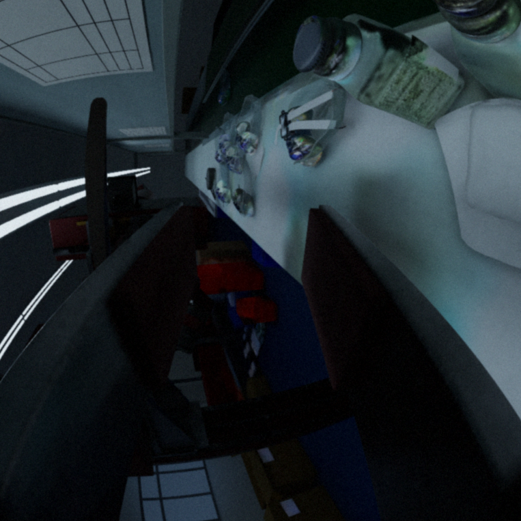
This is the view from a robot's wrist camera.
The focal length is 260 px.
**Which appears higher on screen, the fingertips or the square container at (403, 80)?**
The square container at (403, 80)

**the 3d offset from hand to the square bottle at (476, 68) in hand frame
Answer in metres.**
0.125 m to the right, then 0.088 m up, then 0.046 m forward

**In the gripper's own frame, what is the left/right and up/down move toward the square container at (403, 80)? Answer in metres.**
0.098 m to the right, then 0.077 m up

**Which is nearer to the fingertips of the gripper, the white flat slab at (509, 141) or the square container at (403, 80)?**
The square container

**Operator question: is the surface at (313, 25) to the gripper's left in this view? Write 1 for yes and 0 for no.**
0

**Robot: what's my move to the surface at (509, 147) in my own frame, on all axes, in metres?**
0.165 m to the right, then 0.048 m up, then 0.048 m forward

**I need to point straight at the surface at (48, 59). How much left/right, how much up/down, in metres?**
0.277 m to the left, then 0.182 m up

